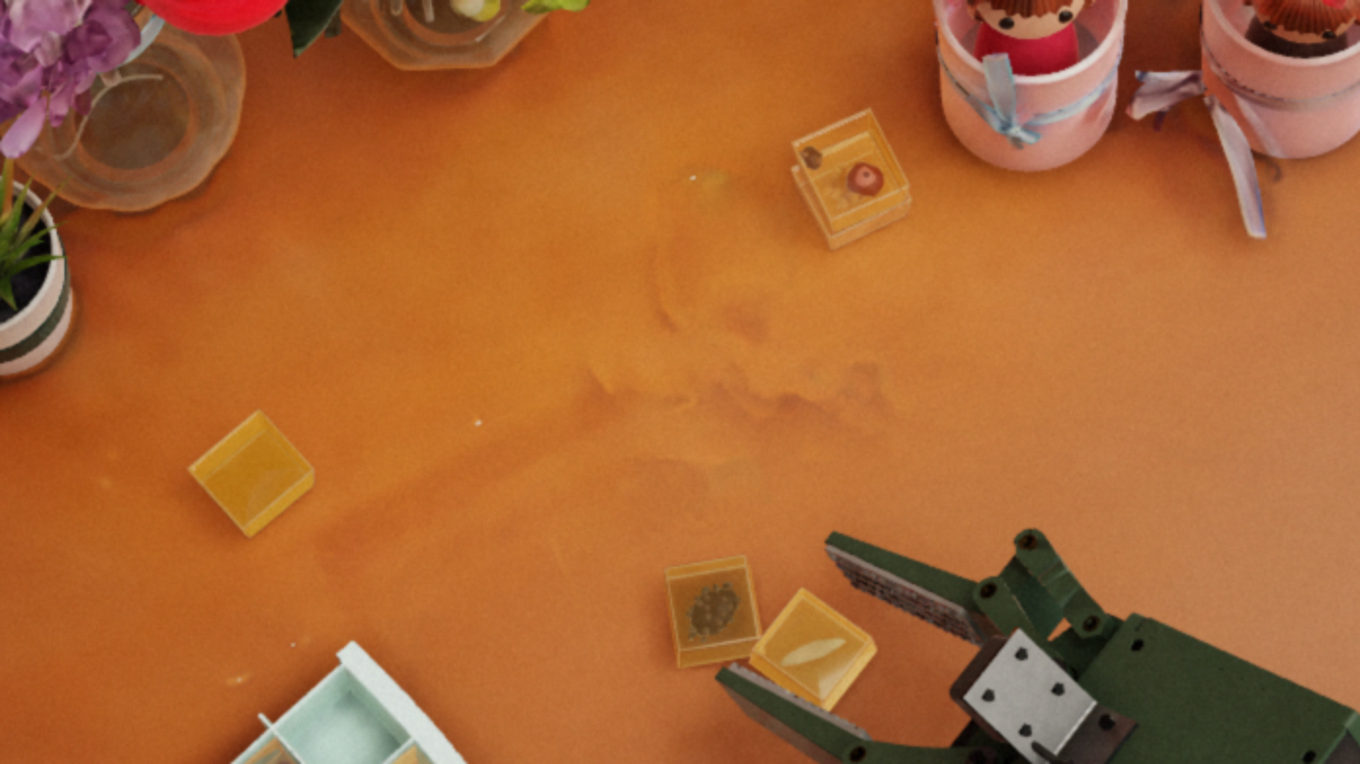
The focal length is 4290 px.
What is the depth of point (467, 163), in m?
1.480
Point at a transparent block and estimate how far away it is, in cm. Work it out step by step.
Location: (798, 641)
Edges: (772, 621), (853, 680)
Size in pixels = √((853 - 772)² + (680 - 621)²) = 100 px
Physical size ≈ 3.4 cm
Depth = focal length · physical size / size in pixels = 4290 · 3.4 / 100 = 145.9 cm
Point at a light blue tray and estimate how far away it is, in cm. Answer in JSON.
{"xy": [333, 720], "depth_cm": 141.4}
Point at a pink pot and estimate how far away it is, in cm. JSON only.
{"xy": [1329, 63], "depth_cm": 139.1}
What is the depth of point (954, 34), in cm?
145.7
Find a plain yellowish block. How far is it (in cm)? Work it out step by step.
Location: (245, 469)
Edges: (217, 505), (291, 443)
Size in pixels = √((291 - 217)² + (505 - 443)²) = 97 px
Physical size ≈ 3.2 cm
Depth = focal length · physical size / size in pixels = 4290 · 3.2 / 97 = 141.5 cm
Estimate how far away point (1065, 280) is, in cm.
145.4
